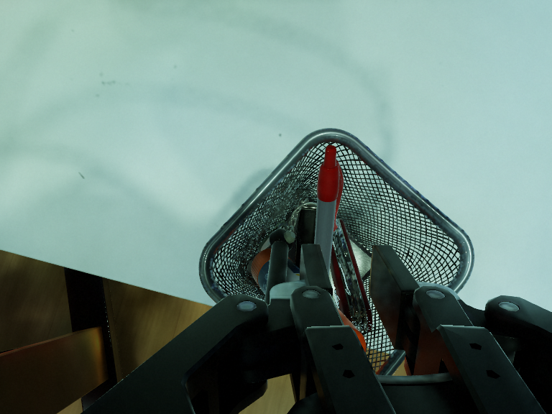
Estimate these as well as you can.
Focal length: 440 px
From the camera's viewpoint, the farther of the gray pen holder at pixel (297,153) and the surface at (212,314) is the gray pen holder at pixel (297,153).
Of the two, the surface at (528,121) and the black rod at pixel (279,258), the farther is the surface at (528,121).
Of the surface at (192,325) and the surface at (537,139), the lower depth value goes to the surface at (192,325).
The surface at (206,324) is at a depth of eleven centimetres.
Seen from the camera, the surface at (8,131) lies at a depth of thirty-one centimetres.
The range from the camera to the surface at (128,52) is thirty-two centimetres.
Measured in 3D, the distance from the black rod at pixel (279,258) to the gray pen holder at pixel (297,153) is seven centimetres.
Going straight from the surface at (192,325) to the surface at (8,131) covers twenty-eight centimetres.
